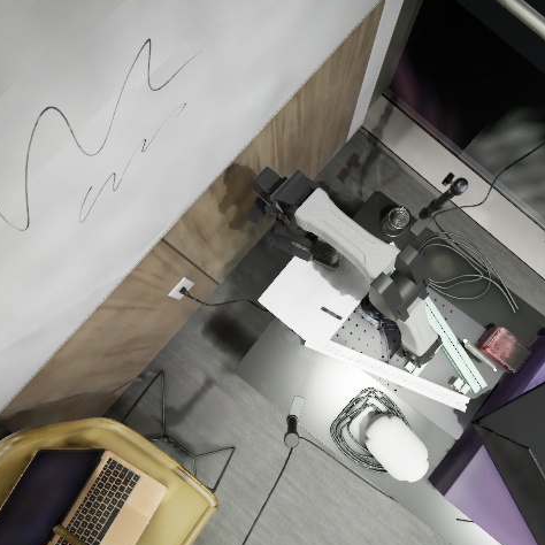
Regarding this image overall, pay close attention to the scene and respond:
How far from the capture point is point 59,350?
1.068 metres

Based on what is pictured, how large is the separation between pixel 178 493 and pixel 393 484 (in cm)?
58.9

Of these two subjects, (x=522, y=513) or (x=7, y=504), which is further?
(x=7, y=504)

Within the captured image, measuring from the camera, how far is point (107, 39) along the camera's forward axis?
22.11 inches

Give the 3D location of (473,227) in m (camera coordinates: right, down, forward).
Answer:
(0.994, -0.222, 1.968)

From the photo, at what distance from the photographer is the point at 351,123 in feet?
6.168

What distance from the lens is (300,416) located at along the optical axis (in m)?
1.025

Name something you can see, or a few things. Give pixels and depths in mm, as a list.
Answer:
- yellow chair [5, 469]: 958 mm
- dark cable coil [365, 463]: 981 mm
- gold laptop [96, 485]: 1133 mm
- red box [513, 352]: 943 mm
- metal cup [397, 220]: 1024 mm

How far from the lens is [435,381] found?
3.306ft

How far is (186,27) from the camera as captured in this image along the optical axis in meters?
0.656

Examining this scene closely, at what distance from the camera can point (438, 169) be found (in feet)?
6.626

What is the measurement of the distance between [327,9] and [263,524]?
1.923 m

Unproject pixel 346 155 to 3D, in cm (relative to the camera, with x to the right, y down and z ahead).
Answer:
(37.4, -57.1, 205.4)

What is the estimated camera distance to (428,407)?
0.998 m

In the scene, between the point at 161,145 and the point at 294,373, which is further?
the point at 294,373

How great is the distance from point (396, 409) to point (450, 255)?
43.2cm

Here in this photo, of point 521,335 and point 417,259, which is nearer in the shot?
point 417,259

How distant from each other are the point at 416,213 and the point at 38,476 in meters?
1.791
